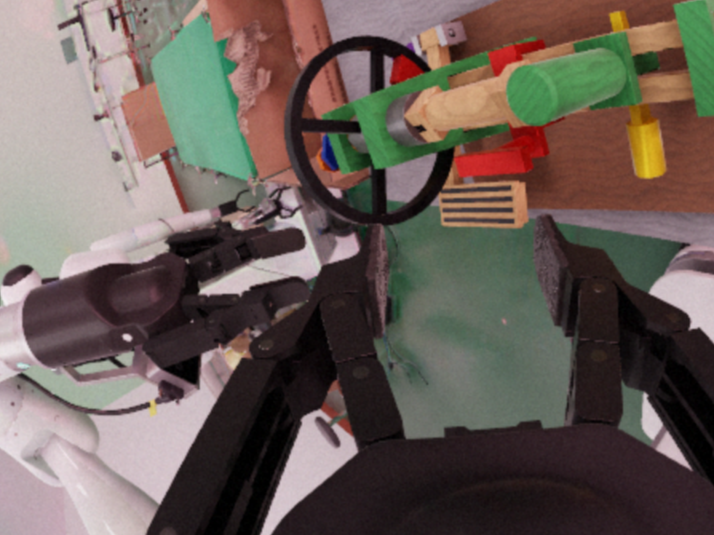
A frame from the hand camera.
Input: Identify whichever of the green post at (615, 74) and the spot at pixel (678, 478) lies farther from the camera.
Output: the green post at (615, 74)
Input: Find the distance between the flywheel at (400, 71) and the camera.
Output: about 26.6 centimetres
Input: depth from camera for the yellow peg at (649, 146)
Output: about 18.5 centimetres
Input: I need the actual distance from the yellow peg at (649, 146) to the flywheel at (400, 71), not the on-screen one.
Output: about 15.3 centimetres
